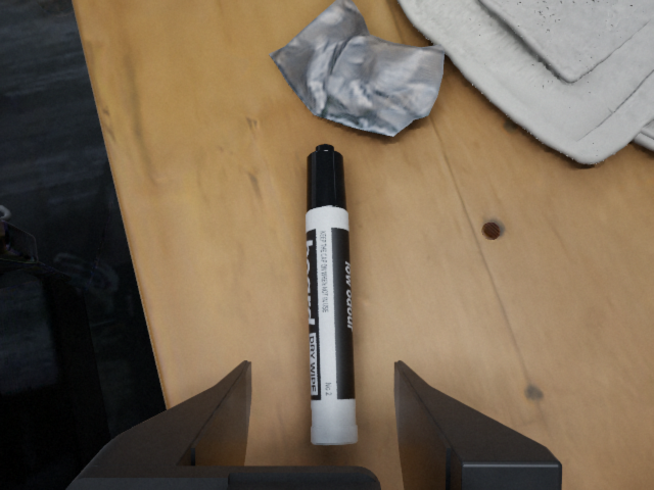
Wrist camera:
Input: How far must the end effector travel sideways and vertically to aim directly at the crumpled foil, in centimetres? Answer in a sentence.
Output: I'd say 2.5 centimeters to the right and 11.4 centimeters up.
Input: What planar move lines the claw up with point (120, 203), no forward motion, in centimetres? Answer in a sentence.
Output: The offset is 8.9 centimeters to the left and 5.7 centimeters up.
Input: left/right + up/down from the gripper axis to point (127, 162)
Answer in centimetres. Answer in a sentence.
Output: To center point (127, 162) on the tool axis, the gripper moves 8.8 centimeters to the left and 7.5 centimeters up.
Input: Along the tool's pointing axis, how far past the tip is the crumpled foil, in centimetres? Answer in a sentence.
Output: That'd be 7.0 centimeters.
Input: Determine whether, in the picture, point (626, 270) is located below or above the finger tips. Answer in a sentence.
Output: Point (626, 270) appears above the finger tips in the picture.
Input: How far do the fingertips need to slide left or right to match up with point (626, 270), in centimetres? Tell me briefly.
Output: Estimate: 12.9 centimeters to the right.
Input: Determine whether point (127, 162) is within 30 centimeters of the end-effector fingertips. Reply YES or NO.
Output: YES.
